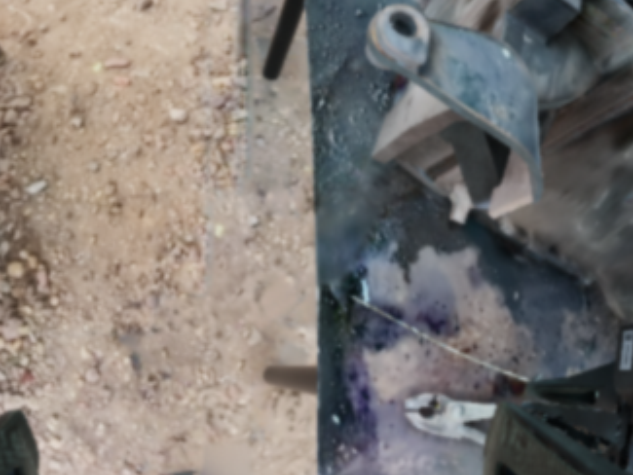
<question>How far apart, point to point, are the slip joint pliers at (448, 425) and the grey engine cylinder block at (581, 47)?
(a) 30.1 centimeters
(b) 128.8 centimeters
(c) 62.3 centimeters</question>
<answer>(a) 30.1 centimeters</answer>
<question>How far apart, point to point, are the point at (482, 333) and the point at (361, 10)?
(a) 18.3 centimeters
(b) 32.8 centimeters
(c) 58.5 centimeters
(d) 104.4 centimeters</question>
<answer>(b) 32.8 centimeters</answer>
<question>How far apart, point to point, are the point at (616, 320) and the point at (386, 411)?
(a) 12.4 centimeters
(b) 27.0 centimeters</question>
<answer>(b) 27.0 centimeters</answer>
<question>How far apart, point to point, are the point at (579, 220) and the point at (349, 90)?
(a) 12.8 centimeters
(b) 76.5 centimeters
(c) 23.2 centimeters
(d) 42.1 centimeters</question>
<answer>(c) 23.2 centimeters</answer>
<question>Say which is nearer to the lens: the point at (351, 6) or the point at (579, 220).
(a) the point at (351, 6)
(b) the point at (579, 220)</question>
<answer>(b) the point at (579, 220)</answer>
<question>Depth estimate for the grey engine cylinder block at (581, 47), please.
(a) 17.4 centimeters
(b) 26.8 centimeters
(c) 41.2 centimeters
(d) 11.3 centimeters</question>
<answer>(b) 26.8 centimeters</answer>
<question>nearer the camera? the point at (616, 320) or the slip joint pliers at (448, 425)
(a) the slip joint pliers at (448, 425)
(b) the point at (616, 320)</question>
<answer>(a) the slip joint pliers at (448, 425)</answer>
<question>depth from camera for the point at (361, 10)
(a) 22.5 centimeters
(b) 10.3 centimeters
(c) 4.8 centimeters
(d) 48.8 centimeters</question>
<answer>(d) 48.8 centimeters</answer>
